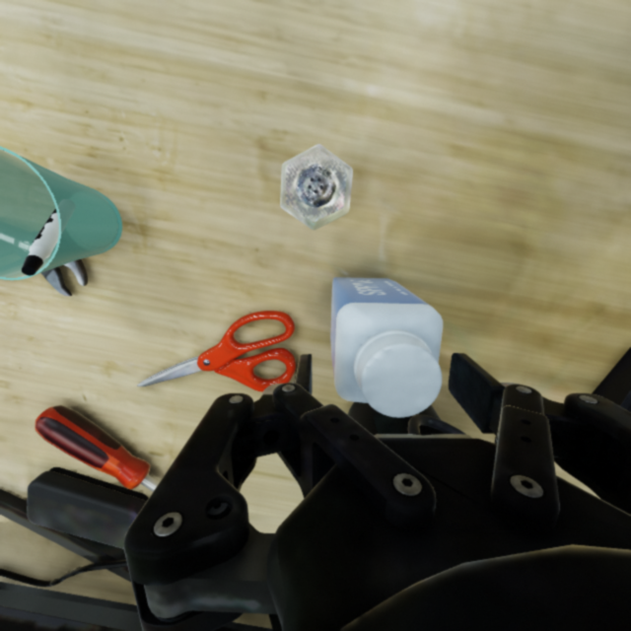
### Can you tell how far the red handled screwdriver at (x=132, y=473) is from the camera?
Close to 29.8 cm.

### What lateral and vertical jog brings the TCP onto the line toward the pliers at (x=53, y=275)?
Shift 26.3 cm to the left and 3.3 cm up.

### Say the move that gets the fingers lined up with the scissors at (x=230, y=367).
Correction is 11.6 cm to the left and 5.2 cm down.

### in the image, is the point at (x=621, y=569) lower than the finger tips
Yes.

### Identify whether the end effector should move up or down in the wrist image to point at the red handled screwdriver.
Looks like down.

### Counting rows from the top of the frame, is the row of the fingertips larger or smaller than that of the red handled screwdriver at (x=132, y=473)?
The row number is smaller for the fingertips.

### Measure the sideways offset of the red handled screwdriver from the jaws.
Just about 21.5 cm to the left.

